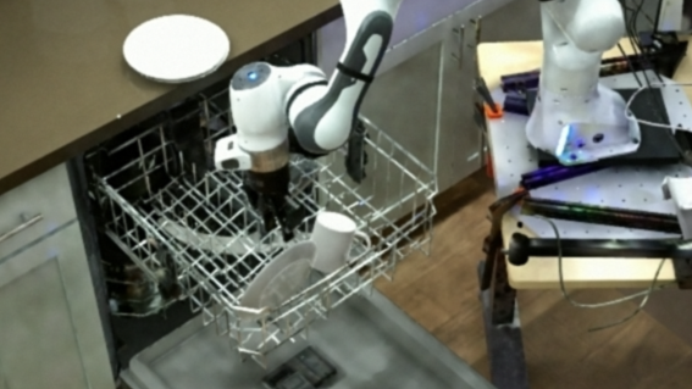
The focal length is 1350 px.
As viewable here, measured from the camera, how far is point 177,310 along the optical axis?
3.235 meters

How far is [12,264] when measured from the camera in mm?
2610

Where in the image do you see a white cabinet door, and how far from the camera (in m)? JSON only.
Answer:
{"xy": [56, 344], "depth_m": 2.848}

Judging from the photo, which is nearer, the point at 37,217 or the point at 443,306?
the point at 37,217

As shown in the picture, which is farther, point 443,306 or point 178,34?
point 443,306

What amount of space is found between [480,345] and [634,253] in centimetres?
125.1

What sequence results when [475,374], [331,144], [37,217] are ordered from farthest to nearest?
[475,374] → [37,217] → [331,144]

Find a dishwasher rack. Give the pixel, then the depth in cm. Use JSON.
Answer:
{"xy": [188, 139], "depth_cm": 285.3}

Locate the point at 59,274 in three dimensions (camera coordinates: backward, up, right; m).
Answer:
(-2.730, -0.162, -0.577)

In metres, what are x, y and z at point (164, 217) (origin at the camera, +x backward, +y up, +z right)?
(-2.815, -0.048, -0.378)

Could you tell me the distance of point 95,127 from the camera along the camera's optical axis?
2.543 metres

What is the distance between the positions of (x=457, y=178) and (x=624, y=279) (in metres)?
1.134

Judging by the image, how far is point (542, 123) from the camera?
101.88 inches

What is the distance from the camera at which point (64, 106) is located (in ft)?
8.481

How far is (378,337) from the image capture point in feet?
10.218

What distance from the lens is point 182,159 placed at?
287.2 centimetres

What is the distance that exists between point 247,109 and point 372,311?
1022 mm

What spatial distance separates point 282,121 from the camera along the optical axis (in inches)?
90.00

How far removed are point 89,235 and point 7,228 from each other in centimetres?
23.2
